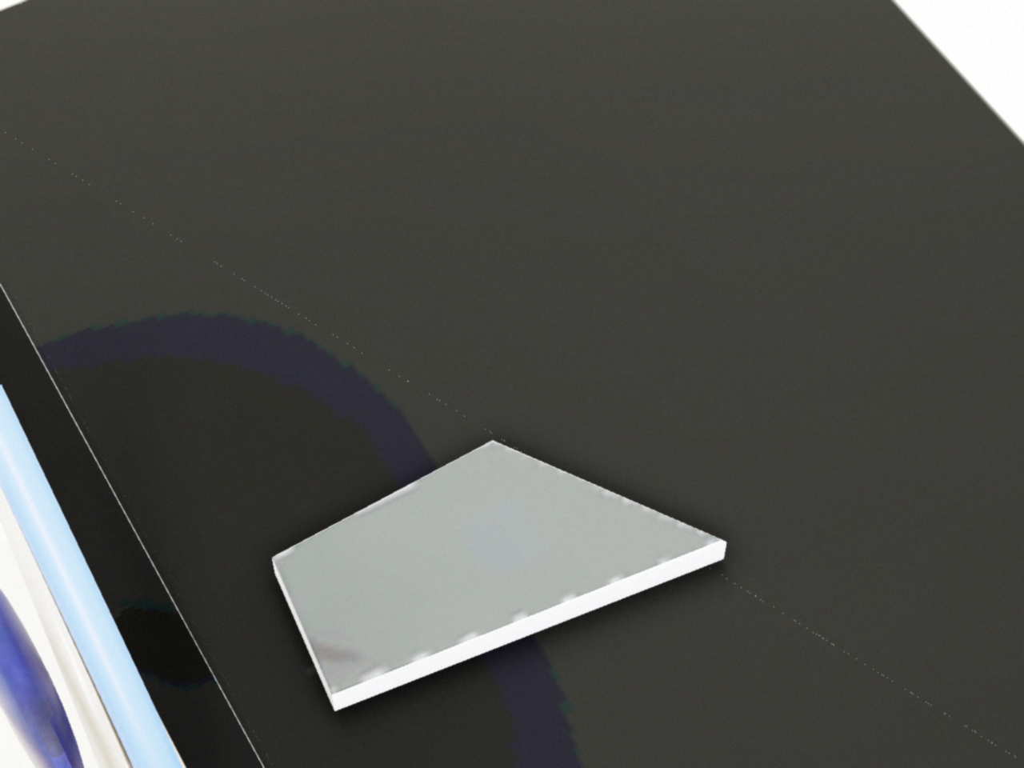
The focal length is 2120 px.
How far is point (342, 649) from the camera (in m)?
0.362
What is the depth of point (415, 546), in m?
0.373
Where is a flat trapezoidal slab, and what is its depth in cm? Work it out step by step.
Pixel: (362, 601)
Edges: (296, 622), (619, 495)
Size in pixels = √((619 - 296)² + (622 - 495)²) = 347 px
True size ≈ 6.2 cm
Distance from the camera = focal length × true size / size in pixels = 2120 × 6.2 / 347 = 37.9 cm
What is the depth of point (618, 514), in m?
0.377
